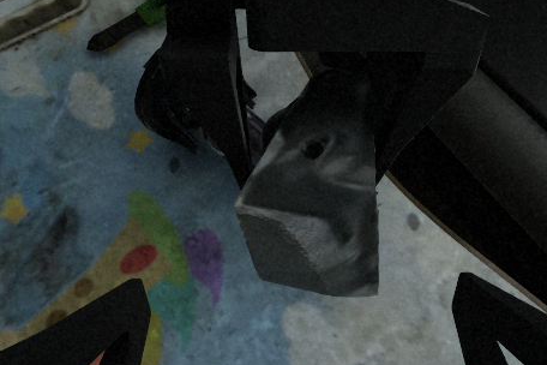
How far must I translate sideways so my jaws align with the green utility knife? [centimetres] Reply in plain English. -> 13.1 centimeters left to line up with the green utility knife.
What's the lateral misalignment of the spot at <72, 22> relative to the jaws? [centimetres] Reply in plain English. -> 19.1 centimeters left, more or less.
How far apart sideways are the gripper tips and the grey faceted block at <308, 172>, and in what direction? [centimetres] Reply in plain English. -> Close to 0.3 centimeters right.
How far must the end effector move forward until its tips are level with the grey faceted block? [centimetres] Reply in plain English. -> Approximately 4.3 centimeters.
The gripper must shift which way to line up with the spot at <367, 355>, left or right? Reply in plain English. -> Right, judging by the image.
If you want to line up with the spot at <62, 108>, is it a left or a right move? Reply in plain English. -> Left, I think.
